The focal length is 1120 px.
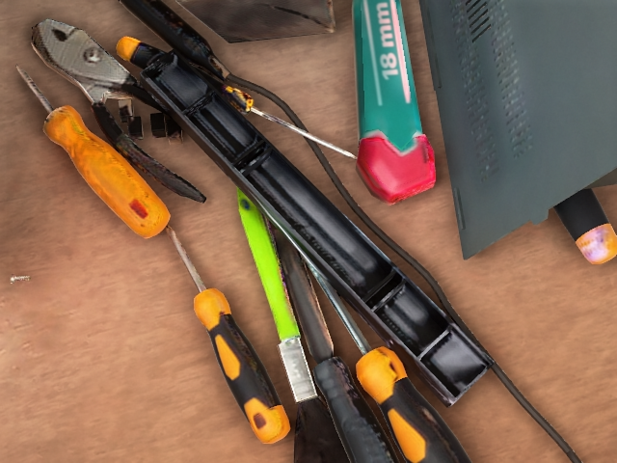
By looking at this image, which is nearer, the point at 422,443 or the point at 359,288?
the point at 422,443

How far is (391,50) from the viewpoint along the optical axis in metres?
0.656

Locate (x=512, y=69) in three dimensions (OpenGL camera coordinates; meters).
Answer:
(0.109, 0.087, -0.602)

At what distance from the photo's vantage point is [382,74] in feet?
2.133

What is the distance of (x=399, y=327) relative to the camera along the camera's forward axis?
608mm

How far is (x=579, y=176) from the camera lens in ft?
1.796

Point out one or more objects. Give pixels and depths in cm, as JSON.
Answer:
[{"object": "soldering iron", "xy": [192, 42], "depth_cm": 65.6}, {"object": "black plastic tray", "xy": [371, 279], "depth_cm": 61.6}, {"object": "pliers", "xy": [76, 67], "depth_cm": 65.8}]

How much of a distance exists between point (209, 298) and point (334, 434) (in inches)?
3.83

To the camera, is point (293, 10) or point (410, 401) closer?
point (410, 401)

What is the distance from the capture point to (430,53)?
67.6cm

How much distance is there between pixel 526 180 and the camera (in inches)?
23.01

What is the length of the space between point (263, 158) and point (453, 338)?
14.4 centimetres

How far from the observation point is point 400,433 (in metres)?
0.573

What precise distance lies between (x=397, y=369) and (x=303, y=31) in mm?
216

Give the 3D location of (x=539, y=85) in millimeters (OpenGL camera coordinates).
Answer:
(119, 75, -580)

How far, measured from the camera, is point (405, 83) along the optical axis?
2.127 feet

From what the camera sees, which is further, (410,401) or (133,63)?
(133,63)

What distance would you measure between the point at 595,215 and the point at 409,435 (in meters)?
0.163
